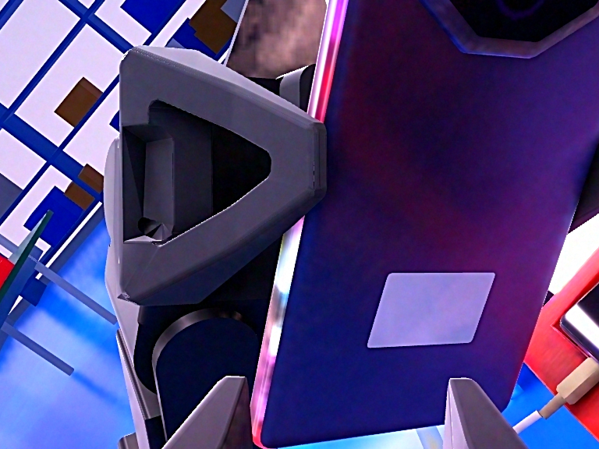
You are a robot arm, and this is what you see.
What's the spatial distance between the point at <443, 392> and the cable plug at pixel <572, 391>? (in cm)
Close to 13 cm.

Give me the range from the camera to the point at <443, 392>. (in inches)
Roughly 9 in.

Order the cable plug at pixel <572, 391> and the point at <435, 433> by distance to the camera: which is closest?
Closer: the cable plug at pixel <572, 391>

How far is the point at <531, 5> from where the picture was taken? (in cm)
Roughly 18 cm.

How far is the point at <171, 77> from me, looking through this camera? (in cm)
Its depth is about 22 cm.

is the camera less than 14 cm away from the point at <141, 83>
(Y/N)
N

